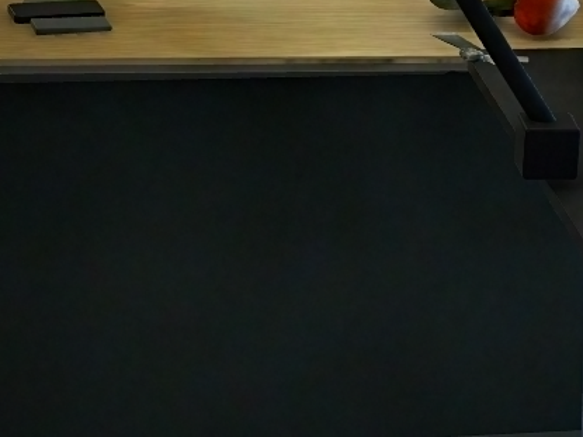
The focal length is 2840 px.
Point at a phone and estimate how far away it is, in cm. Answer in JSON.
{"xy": [34, 9], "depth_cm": 356.8}
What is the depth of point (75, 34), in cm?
351.3
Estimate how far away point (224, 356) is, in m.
4.746
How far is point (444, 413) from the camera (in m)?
4.872
